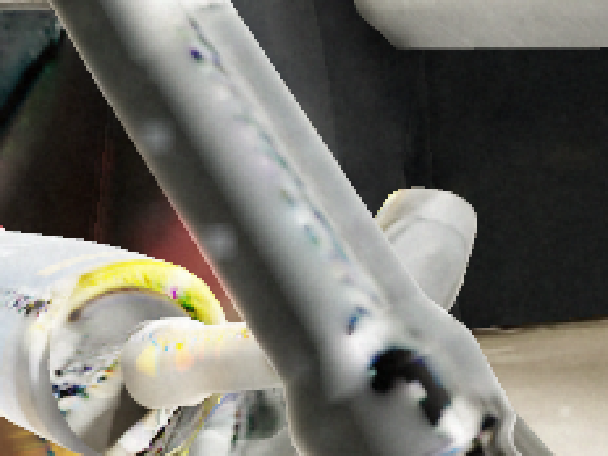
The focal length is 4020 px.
point (585,169) distance from viewpoint - 113.4 centimeters
estimated depth of point (378,103) - 109.8 centimeters
Euclidean distance point (585,169) to point (195,391) - 63.4 centimeters
camera-to-point (145,1) distance - 37.3 centimeters
viewer distance to point (368,190) - 108.9 centimeters
d(point (368,190), point (114,344)) - 57.8 centimeters
point (114,344) depth (from camera) - 51.3 centimeters
